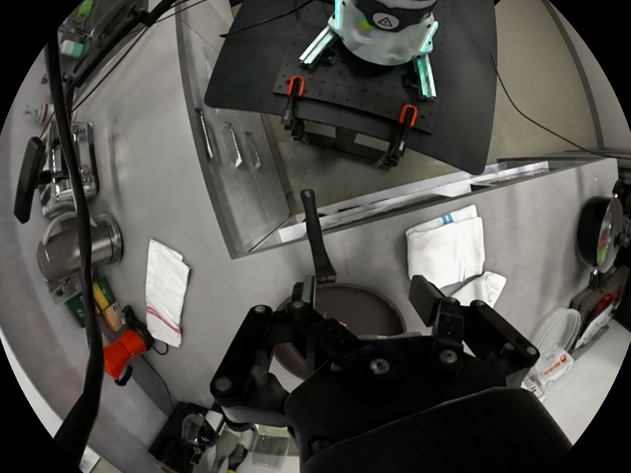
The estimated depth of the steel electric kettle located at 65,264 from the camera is 328 mm.
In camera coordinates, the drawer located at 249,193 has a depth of 791 mm.
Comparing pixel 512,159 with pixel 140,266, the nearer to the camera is pixel 140,266.
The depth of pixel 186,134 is 439 mm.
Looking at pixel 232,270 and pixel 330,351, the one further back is pixel 232,270.
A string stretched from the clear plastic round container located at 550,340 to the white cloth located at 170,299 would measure 1304 mm.
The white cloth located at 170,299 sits 542 mm from the camera.
